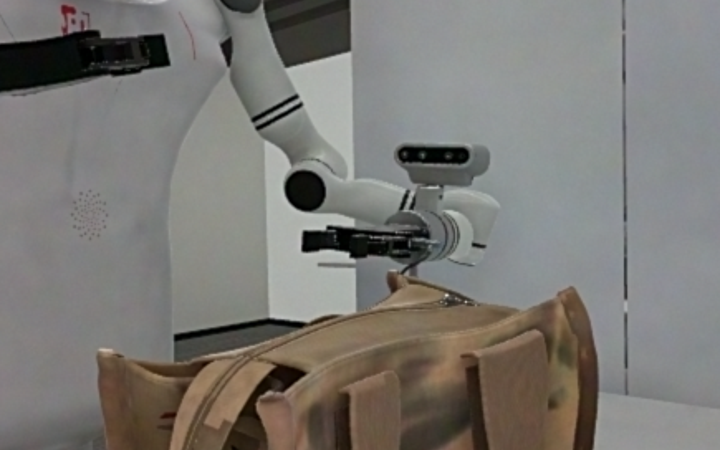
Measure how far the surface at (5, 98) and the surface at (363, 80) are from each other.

About 66.4 centimeters

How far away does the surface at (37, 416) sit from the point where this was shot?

About 56.6 centimeters

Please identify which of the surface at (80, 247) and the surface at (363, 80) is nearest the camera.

The surface at (80, 247)

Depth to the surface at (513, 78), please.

About 102.9 centimeters

